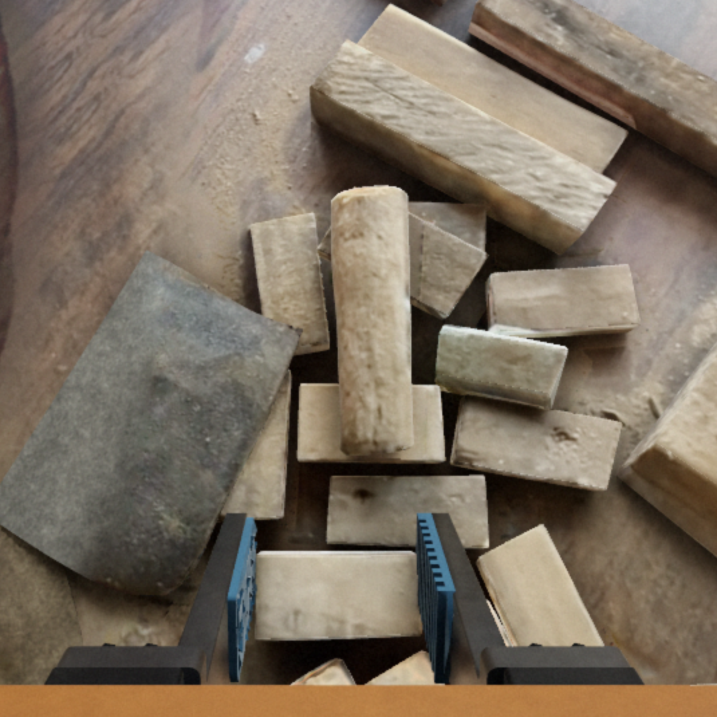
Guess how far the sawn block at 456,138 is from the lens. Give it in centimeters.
23.2 cm
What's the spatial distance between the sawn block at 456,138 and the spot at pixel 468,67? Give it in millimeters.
32 mm
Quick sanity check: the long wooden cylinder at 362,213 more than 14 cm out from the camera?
yes
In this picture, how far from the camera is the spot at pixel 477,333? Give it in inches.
9.1 in
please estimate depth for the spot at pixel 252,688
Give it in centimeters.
12.1 cm
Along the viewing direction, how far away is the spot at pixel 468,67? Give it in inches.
9.7 in
